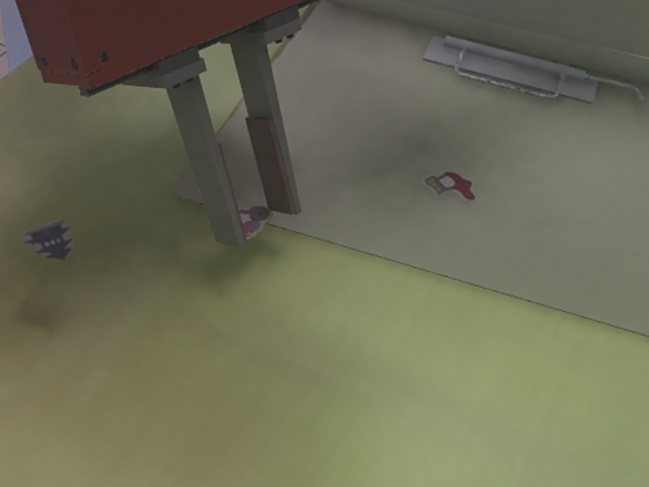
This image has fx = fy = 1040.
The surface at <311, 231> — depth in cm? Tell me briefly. Estimated at 59.4 centimetres.
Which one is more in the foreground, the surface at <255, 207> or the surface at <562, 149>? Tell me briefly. The surface at <255, 207>, it seems.
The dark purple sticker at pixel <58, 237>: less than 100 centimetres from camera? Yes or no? Yes.
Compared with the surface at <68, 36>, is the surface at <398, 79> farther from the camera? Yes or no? Yes.
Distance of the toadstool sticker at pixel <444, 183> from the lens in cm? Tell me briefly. Roughly 63.4 centimetres.
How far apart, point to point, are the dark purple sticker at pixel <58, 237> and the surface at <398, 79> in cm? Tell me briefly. About 26.4 centimetres.
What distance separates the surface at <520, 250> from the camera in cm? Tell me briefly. It's about 59.9 centimetres away.
